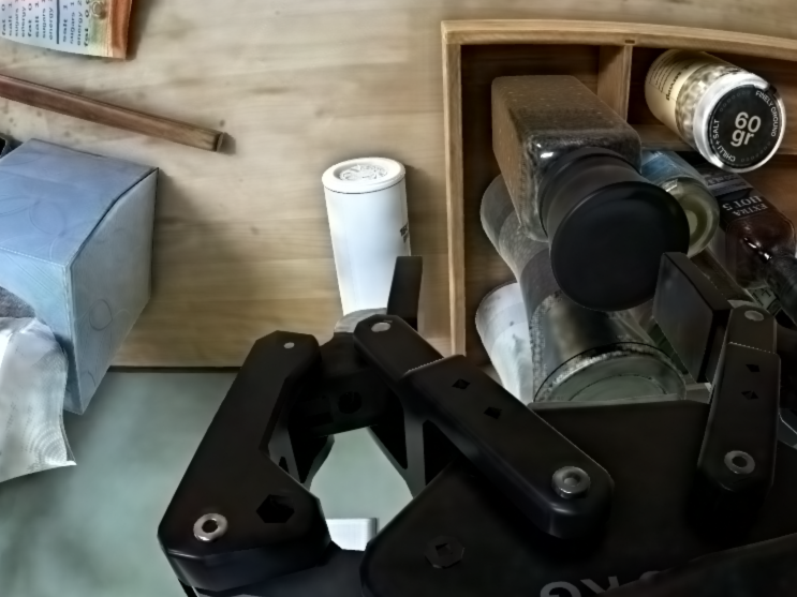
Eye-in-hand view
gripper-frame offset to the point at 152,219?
left: 230 millimeters, down: 53 millimeters and forward: 203 millimeters
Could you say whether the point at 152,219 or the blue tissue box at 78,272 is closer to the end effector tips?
the blue tissue box at 78,272
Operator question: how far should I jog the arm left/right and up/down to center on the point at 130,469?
left: 254 millimeters and down: 210 millimeters
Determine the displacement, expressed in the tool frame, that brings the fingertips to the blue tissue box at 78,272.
left: 220 millimeters, down: 40 millimeters and forward: 88 millimeters
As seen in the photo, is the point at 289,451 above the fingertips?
no
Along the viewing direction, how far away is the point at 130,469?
359 millimeters
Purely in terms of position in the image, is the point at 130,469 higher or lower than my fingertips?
lower
